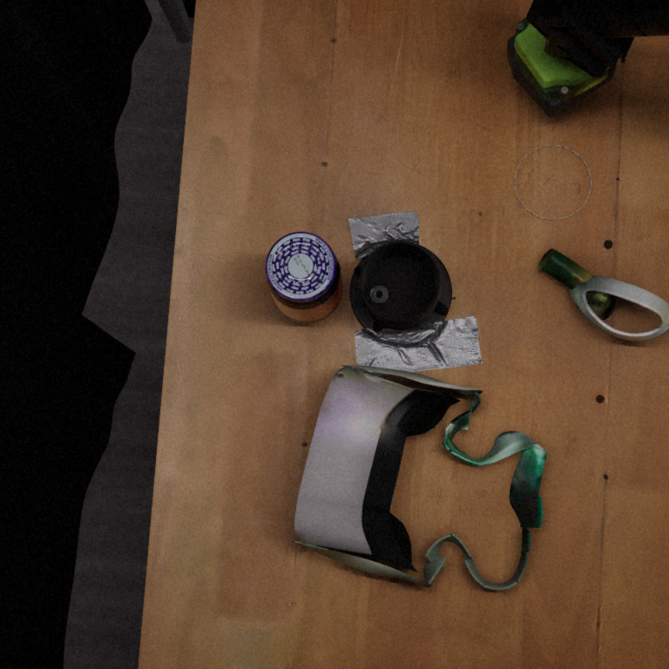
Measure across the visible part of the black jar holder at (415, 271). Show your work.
Physical size ≈ 16.5 cm
Opposite edges: (401, 212), (420, 370)
Apparent size = sqrt((420 - 401)^2 + (370 - 212)^2) = 159 px
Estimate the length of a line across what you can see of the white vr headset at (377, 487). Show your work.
Physical size ≈ 19.5 cm
Opposite edges: (357, 568), (408, 372)
Apparent size = sqrt((408 - 357)^2 + (568 - 372)^2) = 203 px
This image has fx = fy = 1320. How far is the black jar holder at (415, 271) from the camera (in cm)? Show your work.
Depth = focal length * physical size / apparent size = 1320 * 16.5 / 159 = 137.0 cm
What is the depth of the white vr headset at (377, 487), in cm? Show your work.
Depth = focal length * physical size / apparent size = 1320 * 19.5 / 203 = 126.8 cm
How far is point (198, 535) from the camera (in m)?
1.329
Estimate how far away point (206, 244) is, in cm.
137.1
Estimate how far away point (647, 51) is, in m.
1.380
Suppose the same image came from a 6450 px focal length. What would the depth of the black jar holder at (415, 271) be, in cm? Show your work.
Depth = focal length * physical size / apparent size = 6450 * 16.5 / 159 = 669.3 cm
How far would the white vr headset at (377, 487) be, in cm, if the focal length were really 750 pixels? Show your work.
Depth = focal length * physical size / apparent size = 750 * 19.5 / 203 = 72.0 cm
